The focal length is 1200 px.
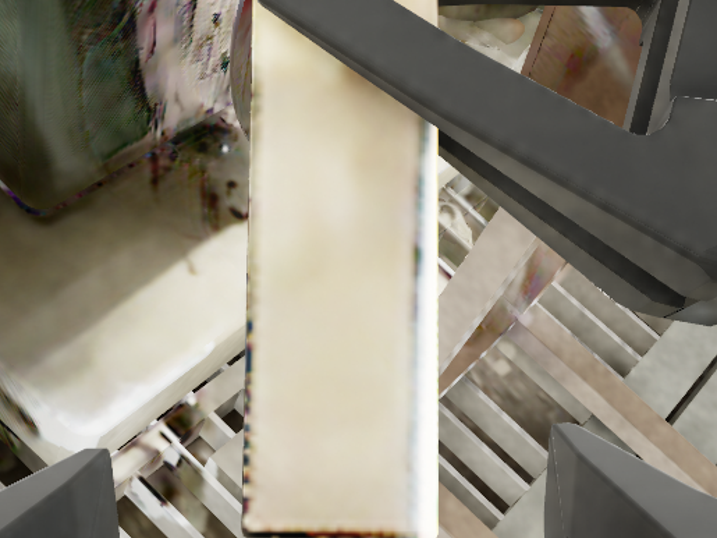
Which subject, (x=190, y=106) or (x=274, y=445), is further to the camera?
(x=190, y=106)

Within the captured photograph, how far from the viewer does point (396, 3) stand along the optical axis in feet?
0.545

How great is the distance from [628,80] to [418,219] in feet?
1.065

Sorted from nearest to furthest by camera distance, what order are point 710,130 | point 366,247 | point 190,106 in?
point 710,130 < point 366,247 < point 190,106

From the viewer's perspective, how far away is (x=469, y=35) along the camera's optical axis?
1.017 metres

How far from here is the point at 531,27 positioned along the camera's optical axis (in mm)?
1033

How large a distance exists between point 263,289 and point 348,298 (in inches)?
0.47

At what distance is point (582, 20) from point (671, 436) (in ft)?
1.607

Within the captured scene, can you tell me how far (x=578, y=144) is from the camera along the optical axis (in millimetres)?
153

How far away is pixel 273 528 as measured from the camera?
16.3 centimetres

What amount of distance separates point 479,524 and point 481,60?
0.658 metres

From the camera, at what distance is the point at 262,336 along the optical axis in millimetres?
167

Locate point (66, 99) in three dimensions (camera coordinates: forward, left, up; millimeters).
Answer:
(716, 174, 100)

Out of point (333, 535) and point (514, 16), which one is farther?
point (514, 16)

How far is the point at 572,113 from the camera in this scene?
0.154 metres

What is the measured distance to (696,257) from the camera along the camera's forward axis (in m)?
0.145

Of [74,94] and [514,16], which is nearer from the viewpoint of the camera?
[74,94]

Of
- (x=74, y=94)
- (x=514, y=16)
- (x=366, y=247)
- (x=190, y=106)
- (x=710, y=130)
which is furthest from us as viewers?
(x=514, y=16)

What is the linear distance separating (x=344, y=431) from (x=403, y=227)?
0.097 ft

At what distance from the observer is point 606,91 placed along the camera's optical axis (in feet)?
1.577

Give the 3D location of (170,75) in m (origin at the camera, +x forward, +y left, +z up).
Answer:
(0.799, 0.125, 0.128)

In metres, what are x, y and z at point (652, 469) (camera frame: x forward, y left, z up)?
(0.108, -0.027, -0.018)
